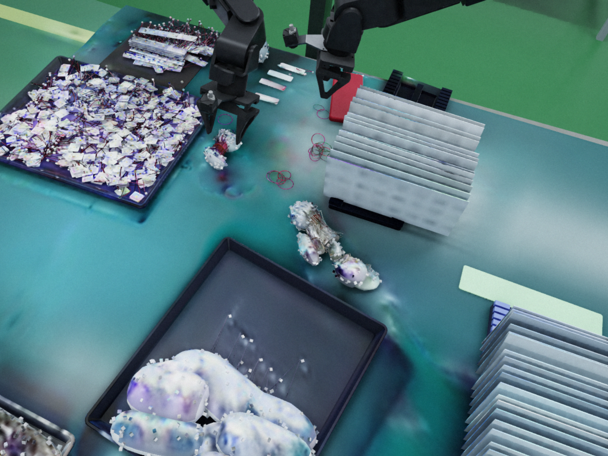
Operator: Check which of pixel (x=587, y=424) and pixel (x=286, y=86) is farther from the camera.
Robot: That would be pixel (x=286, y=86).
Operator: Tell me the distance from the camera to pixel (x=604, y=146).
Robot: It's 1179 millimetres away.
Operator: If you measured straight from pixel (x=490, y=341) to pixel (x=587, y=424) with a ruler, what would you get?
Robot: About 179 millimetres apart.
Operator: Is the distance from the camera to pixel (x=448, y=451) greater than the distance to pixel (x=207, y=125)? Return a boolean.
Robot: False
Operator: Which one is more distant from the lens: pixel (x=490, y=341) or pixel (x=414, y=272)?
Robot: Pixel (x=414, y=272), it's more distant.
